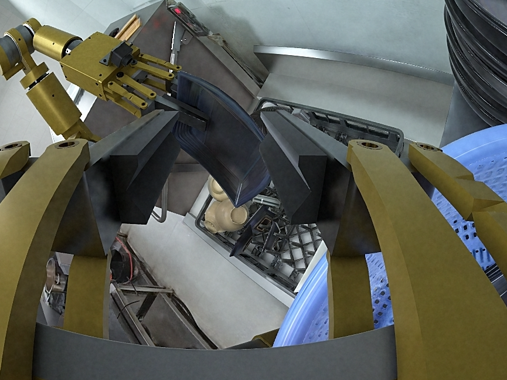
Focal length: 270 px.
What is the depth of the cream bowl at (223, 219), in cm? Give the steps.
Physical span ≈ 10.2 cm
Opposite edges: (215, 211), (247, 221)
Apparent span = √((247 − 215)² + (221 − 211)²) = 34 px
Depth = focal length × physical span ÷ apparent span = 270 × 10.2 ÷ 34 = 81.0 cm
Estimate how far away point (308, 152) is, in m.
0.07
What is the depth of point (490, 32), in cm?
11.2
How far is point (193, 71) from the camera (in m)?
0.83
